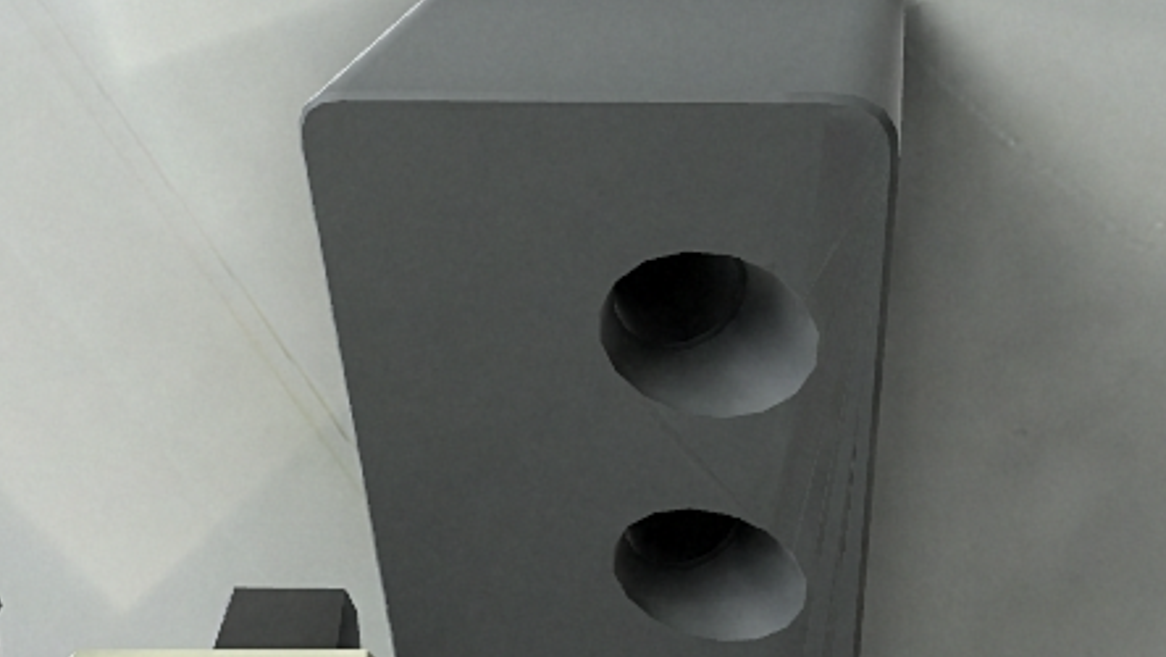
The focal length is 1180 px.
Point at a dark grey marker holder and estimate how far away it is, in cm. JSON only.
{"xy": [594, 180], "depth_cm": 9.3}
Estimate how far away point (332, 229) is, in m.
0.105
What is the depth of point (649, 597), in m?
0.116
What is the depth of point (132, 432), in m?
0.179
